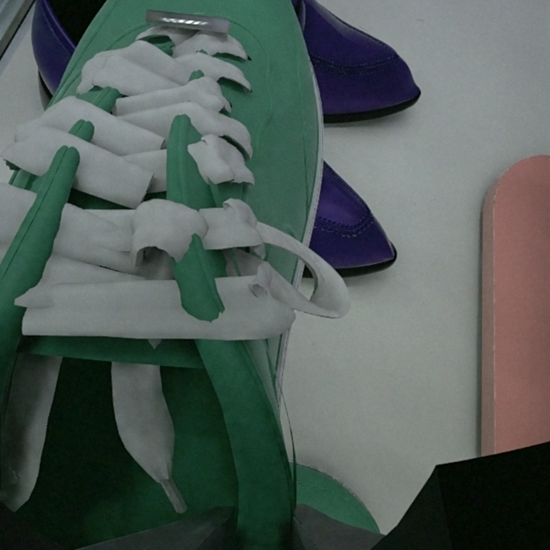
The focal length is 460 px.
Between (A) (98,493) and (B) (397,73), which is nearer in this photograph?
(A) (98,493)

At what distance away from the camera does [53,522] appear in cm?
11.6

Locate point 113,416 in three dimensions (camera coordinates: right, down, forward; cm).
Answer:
(-4.5, 3.9, 12.8)

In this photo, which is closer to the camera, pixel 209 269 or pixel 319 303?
pixel 209 269

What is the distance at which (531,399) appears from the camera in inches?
14.36

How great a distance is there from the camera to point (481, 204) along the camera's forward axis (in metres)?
0.449

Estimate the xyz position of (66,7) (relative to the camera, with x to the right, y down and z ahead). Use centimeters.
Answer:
(-14.2, -18.3, 31.3)

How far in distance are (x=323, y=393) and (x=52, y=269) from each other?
0.990 feet

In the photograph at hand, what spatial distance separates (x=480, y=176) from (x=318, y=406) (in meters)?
0.289

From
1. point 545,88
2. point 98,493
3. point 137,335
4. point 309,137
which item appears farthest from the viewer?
point 545,88

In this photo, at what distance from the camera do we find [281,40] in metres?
0.150

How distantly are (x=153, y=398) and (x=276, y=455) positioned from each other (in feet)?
0.070

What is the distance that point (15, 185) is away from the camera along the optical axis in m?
0.078

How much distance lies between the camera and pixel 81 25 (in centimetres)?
33.0

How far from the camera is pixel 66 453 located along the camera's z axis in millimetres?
123

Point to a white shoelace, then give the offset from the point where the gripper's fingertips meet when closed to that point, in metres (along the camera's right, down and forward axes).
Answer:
(82, 290), offset (-0.023, -0.044, -0.034)

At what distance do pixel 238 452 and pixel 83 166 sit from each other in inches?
1.99

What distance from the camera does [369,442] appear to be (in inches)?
13.47
